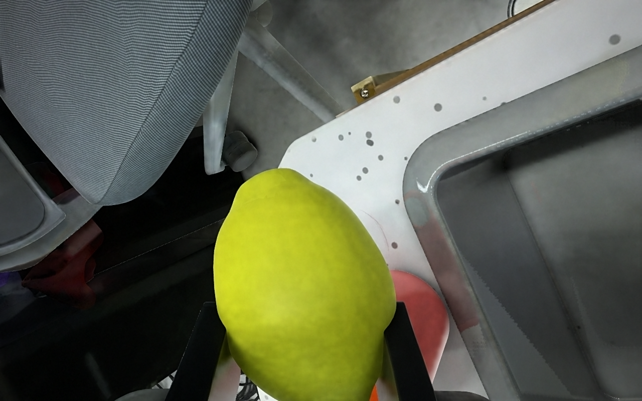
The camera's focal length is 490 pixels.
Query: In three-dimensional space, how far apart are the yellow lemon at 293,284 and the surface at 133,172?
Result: 439 millimetres or so.
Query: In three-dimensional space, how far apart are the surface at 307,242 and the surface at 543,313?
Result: 185 millimetres or so.
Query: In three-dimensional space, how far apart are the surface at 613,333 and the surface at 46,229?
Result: 531 millimetres or so.
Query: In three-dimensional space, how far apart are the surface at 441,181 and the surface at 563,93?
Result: 56 millimetres or so.
